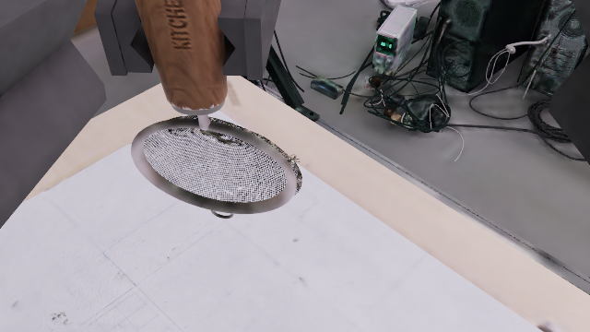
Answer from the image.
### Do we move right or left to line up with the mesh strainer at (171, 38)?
left

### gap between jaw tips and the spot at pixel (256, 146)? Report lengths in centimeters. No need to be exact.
around 12 centimeters

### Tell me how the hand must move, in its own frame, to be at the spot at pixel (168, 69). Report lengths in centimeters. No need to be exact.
left by 5 centimeters, down by 3 centimeters and forward by 6 centimeters

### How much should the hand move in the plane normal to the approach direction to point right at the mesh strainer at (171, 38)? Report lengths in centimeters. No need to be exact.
left by 4 centimeters and down by 2 centimeters

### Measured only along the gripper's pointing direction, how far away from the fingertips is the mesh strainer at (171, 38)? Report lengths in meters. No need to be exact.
around 0.05 meters

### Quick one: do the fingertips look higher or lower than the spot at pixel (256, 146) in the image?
higher

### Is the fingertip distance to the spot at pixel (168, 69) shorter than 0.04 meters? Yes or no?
no

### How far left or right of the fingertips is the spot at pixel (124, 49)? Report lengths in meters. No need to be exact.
left by 0.06 meters

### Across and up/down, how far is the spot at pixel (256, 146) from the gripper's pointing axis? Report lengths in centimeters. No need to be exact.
left by 2 centimeters and down by 7 centimeters

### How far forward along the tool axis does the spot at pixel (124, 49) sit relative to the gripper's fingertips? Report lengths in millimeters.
around 61 millimeters

